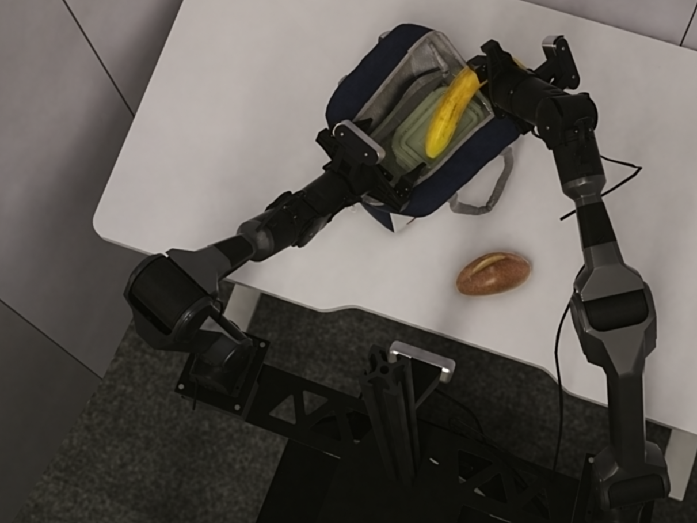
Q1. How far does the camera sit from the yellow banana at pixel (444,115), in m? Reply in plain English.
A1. The range from the camera to the yellow banana at pixel (444,115) is 1.91 m.

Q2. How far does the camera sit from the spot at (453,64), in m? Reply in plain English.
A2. From where the picture was taken, the spot at (453,64) is about 2.08 m away.

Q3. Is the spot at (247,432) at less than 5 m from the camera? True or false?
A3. true

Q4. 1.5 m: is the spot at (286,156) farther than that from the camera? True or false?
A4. true

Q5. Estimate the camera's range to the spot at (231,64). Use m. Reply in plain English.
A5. The camera is separated from the spot at (231,64) by 2.24 m.

